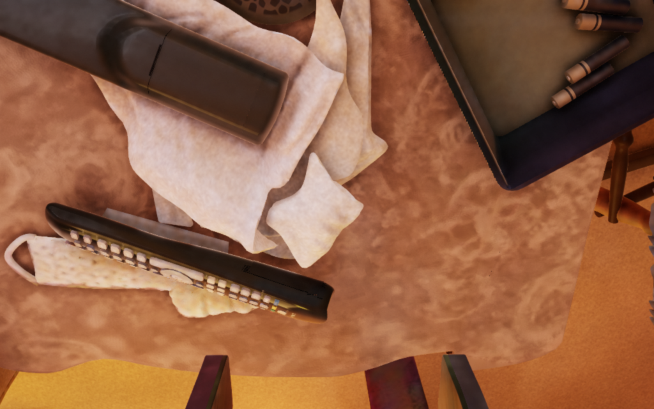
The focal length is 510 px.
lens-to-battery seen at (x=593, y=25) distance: 34.8 centimetres
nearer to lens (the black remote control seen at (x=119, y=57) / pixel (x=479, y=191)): the black remote control seen at (x=119, y=57)
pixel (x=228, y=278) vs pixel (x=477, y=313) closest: pixel (x=228, y=278)
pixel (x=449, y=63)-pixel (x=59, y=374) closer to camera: pixel (x=449, y=63)
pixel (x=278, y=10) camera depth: 33.8 centimetres
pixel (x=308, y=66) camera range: 33.7 centimetres
